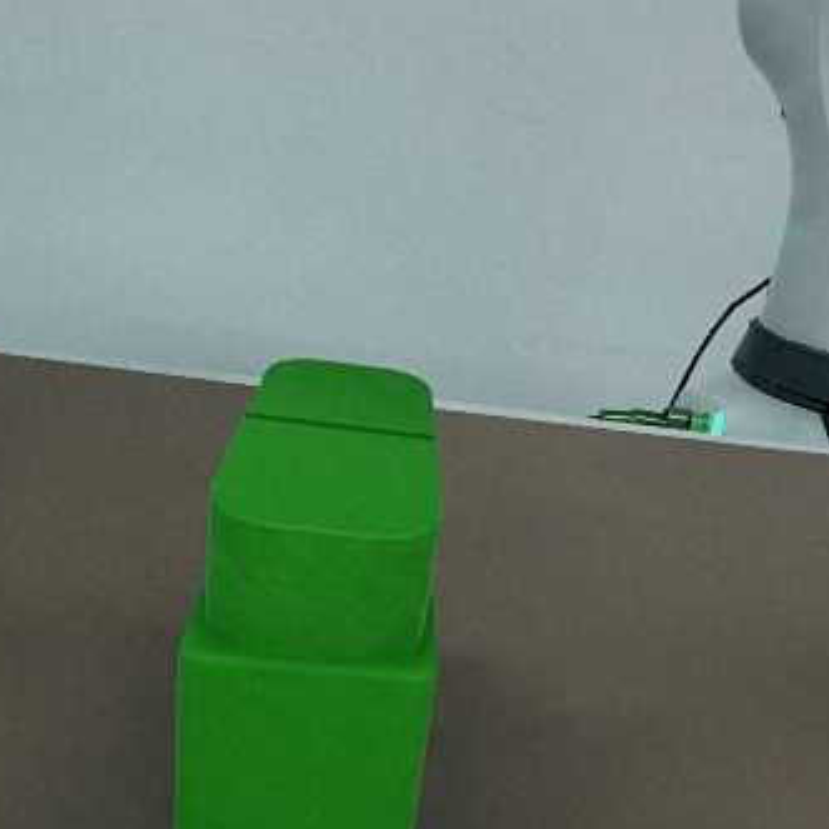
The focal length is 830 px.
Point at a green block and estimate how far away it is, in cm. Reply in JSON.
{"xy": [286, 667], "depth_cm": 9.3}
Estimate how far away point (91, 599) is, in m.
0.227
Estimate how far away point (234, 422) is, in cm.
35.2
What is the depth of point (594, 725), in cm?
20.6
